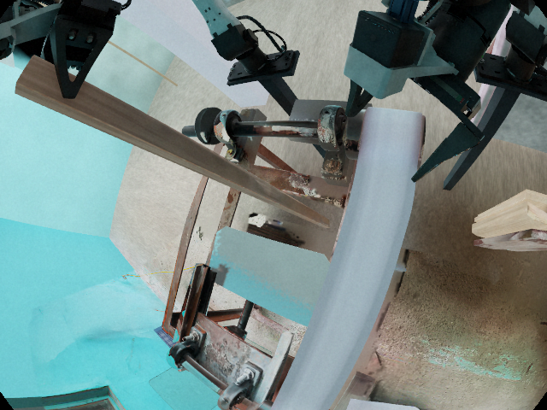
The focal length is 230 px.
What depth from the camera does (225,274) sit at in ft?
2.055

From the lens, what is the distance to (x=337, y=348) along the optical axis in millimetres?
309

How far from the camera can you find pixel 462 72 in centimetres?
11.5

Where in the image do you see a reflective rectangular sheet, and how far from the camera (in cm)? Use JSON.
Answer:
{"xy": [266, 283], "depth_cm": 55.0}

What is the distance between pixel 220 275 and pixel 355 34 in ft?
2.134

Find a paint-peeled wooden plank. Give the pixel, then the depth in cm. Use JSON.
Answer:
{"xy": [511, 238], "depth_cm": 45.6}

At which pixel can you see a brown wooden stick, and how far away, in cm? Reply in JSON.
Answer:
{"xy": [161, 143], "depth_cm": 23.4}

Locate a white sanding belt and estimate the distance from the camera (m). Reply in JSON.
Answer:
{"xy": [328, 325], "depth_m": 0.327}

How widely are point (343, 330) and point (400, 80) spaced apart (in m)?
0.345

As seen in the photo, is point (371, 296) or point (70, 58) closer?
point (70, 58)

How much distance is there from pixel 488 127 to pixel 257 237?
708mm

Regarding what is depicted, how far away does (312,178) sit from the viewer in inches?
22.46

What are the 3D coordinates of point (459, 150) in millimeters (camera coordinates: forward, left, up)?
(128, -140, 41)

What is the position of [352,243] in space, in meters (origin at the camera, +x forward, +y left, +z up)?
(0.342, -0.125, -0.061)

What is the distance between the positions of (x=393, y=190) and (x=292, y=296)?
1.088 feet

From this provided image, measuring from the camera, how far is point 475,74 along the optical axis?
0.874 feet

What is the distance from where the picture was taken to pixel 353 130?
1.232ft

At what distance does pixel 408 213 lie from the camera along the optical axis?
0.992 ft

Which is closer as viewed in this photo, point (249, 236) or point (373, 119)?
point (373, 119)

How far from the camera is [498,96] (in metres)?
0.288

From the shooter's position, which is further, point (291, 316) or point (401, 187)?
point (291, 316)
